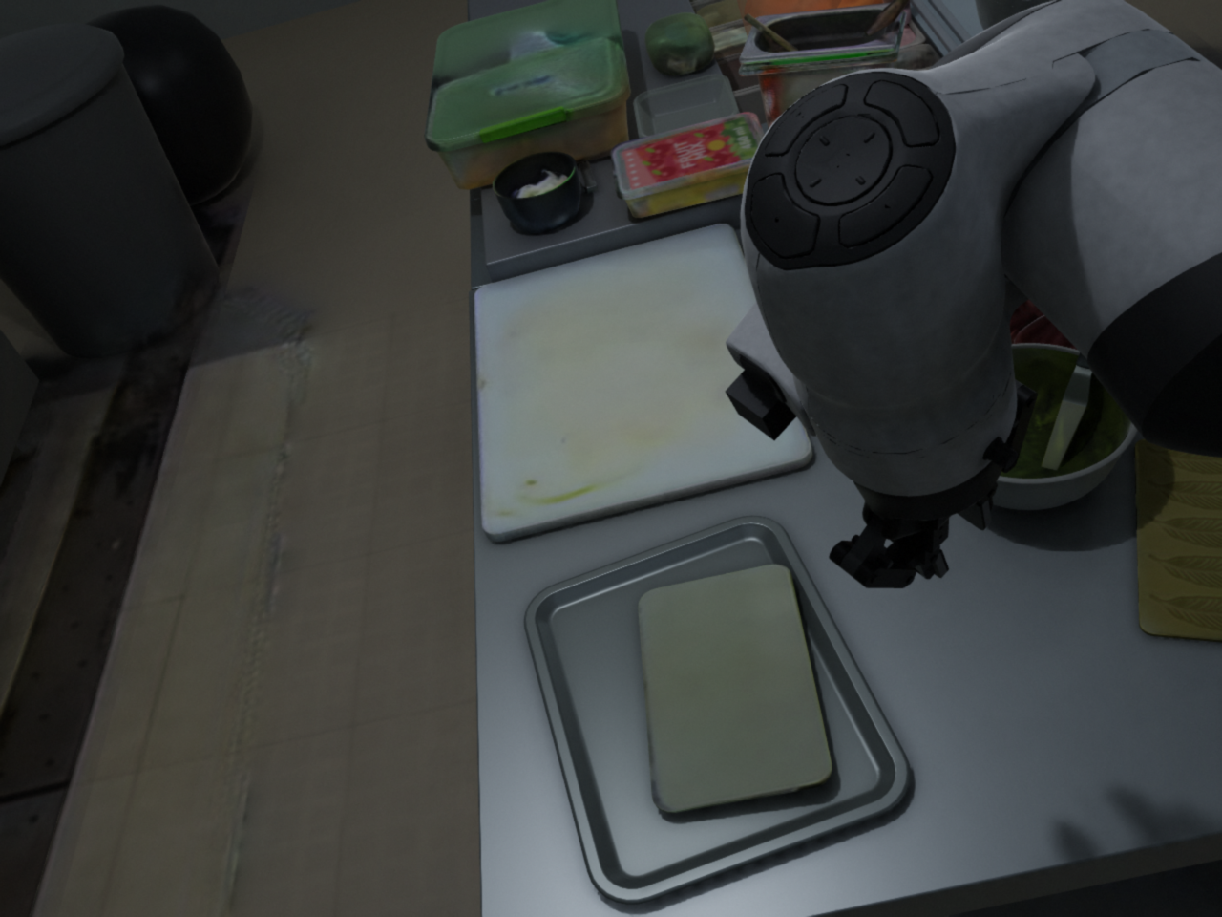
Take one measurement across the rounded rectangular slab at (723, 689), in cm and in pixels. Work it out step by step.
Actual size ≈ 12.8 cm
Endpoints: (645, 705), (812, 672)
Size in the image = √((812 − 645)² + (705 − 672)²) = 170 px
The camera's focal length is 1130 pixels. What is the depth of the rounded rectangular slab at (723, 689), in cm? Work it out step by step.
Depth = focal length × actual size / size in the image = 1130 × 12.8 / 170 = 85.1 cm
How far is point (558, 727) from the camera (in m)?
0.862
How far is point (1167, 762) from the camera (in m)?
0.745
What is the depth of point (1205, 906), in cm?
100.4
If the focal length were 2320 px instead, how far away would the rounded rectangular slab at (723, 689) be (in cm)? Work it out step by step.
Depth = focal length × actual size / size in the image = 2320 × 12.8 / 170 = 174.7 cm
